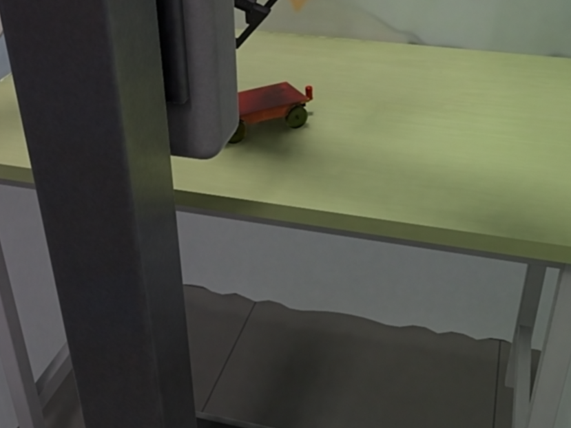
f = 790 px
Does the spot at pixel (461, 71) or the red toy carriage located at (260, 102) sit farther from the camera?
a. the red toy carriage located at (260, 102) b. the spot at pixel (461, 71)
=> b
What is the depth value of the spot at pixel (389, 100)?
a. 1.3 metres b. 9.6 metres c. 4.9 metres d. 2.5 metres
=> a
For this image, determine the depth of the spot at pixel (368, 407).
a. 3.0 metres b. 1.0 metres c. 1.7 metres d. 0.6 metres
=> c
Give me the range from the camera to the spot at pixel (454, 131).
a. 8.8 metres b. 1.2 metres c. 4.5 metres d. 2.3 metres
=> b
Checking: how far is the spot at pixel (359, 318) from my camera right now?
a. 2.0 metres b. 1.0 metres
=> a
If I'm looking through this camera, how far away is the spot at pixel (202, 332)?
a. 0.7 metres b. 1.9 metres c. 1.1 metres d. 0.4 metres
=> b
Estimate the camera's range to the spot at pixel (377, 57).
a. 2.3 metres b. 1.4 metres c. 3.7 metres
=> b
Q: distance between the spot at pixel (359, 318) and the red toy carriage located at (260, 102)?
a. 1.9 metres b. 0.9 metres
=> b
